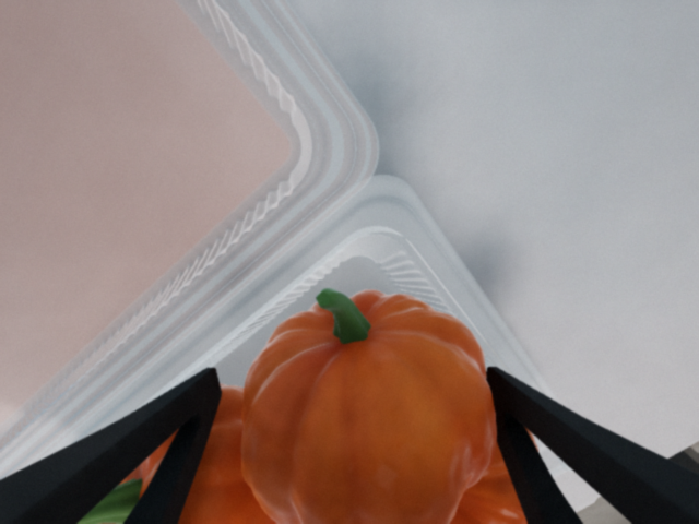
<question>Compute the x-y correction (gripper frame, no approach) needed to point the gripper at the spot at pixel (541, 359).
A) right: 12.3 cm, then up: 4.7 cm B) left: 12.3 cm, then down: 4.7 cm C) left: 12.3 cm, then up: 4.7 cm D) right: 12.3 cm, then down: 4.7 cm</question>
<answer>D</answer>
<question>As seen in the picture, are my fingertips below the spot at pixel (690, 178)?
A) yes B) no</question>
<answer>A</answer>
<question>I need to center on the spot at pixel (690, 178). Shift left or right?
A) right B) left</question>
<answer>A</answer>
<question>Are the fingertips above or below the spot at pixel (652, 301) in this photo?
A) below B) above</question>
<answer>A</answer>
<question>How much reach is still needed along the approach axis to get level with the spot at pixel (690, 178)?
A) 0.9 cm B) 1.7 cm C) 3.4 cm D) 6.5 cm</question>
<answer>D</answer>
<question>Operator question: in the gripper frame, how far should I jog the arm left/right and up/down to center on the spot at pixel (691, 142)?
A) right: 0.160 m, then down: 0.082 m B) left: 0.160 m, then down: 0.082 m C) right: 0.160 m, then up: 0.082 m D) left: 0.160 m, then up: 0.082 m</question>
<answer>C</answer>
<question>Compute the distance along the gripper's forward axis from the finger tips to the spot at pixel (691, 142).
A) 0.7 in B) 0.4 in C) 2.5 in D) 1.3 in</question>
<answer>C</answer>
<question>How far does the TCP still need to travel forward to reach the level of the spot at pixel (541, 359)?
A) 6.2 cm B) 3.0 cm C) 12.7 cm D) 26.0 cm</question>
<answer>A</answer>
